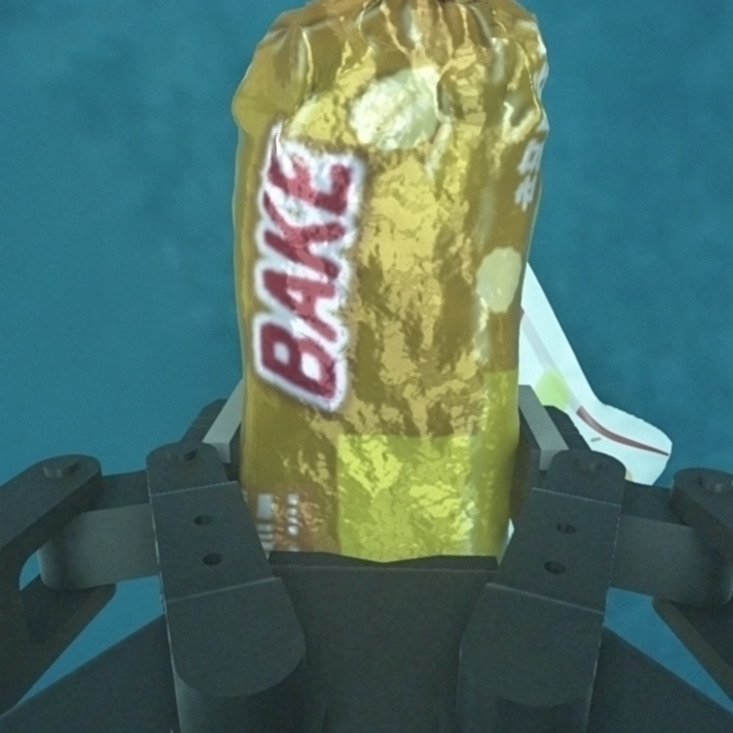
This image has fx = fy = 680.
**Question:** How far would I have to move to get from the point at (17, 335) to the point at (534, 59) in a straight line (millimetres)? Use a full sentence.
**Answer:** The 3D distance between the point at (17, 335) and the point at (534, 59) comes to 253 millimetres.

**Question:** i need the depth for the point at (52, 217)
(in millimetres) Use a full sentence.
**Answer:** The distance from the camera to the point at (52, 217) is 269 millimetres.

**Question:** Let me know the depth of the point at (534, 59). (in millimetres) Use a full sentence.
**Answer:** Seen from the camera, the point at (534, 59) lies at a depth of 103 millimetres.

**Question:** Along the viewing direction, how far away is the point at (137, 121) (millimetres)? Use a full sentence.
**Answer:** Relative to the camera, the point at (137, 121) sits at a depth of 257 millimetres.

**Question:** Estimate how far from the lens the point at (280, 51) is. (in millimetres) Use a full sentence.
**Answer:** The camera is separated from the point at (280, 51) by 103 millimetres.

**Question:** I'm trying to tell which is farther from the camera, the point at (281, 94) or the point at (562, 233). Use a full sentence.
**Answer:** Measured from the camera, the farther of the point at (281, 94) and the point at (562, 233) is the point at (562, 233).

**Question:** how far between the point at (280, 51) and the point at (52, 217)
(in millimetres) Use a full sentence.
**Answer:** distance from the point at (280, 51) to the point at (52, 217) is roughly 200 millimetres

